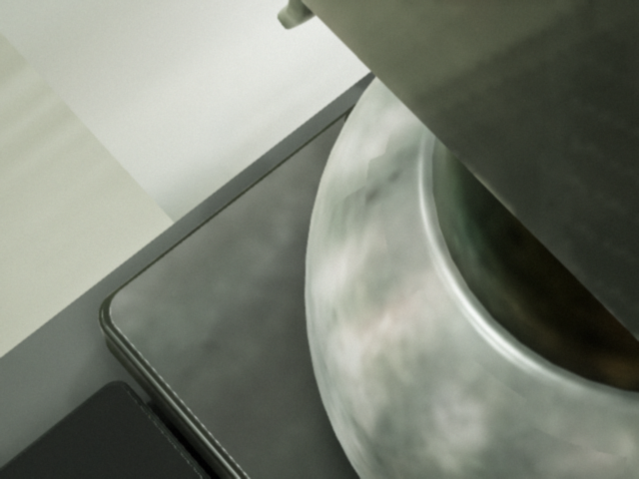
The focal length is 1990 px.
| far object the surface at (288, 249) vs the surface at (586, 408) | the surface at (288, 249) |
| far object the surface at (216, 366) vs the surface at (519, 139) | the surface at (216, 366) |
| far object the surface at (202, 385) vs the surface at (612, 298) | the surface at (202, 385) |
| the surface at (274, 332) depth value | 57.1 cm |
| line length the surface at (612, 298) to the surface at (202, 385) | 34.9 cm |
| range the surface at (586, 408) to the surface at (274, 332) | 14.5 cm |
